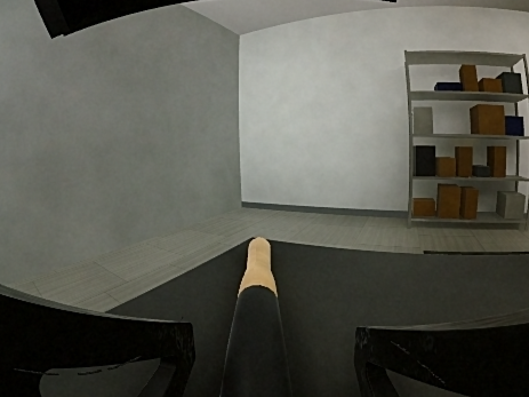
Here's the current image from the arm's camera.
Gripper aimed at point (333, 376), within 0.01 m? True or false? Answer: False
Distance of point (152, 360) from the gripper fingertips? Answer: Approx. 0.052 m
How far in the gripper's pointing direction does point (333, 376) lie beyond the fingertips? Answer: Approx. 0.005 m
